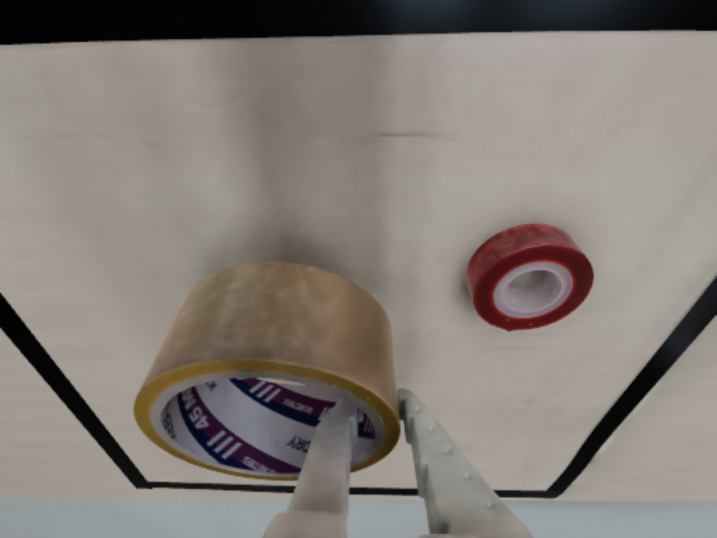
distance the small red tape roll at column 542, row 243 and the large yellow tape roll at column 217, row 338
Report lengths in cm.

13.9 centimetres.

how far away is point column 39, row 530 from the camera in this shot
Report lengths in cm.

48.9 centimetres.

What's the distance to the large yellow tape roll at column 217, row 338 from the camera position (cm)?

11.4 centimetres.

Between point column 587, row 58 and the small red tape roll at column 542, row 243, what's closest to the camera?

Point column 587, row 58.

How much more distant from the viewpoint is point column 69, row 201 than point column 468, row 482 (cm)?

7.3 centimetres.

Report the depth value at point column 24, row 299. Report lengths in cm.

22.0 centimetres.

